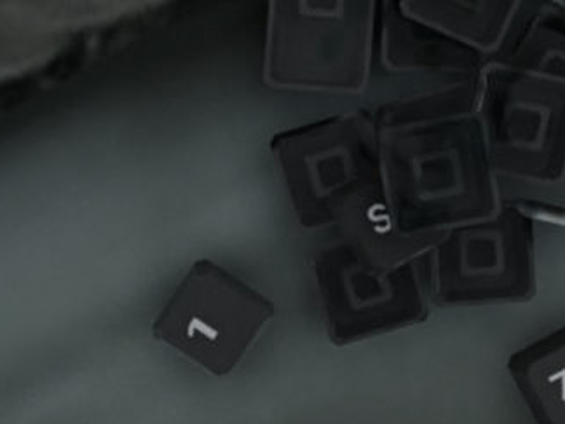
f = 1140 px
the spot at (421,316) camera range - 193 millimeters
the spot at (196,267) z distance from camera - 194 millimeters
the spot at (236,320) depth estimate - 191 millimeters
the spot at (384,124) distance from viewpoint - 191 millimeters
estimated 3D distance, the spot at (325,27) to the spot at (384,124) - 20 millimeters
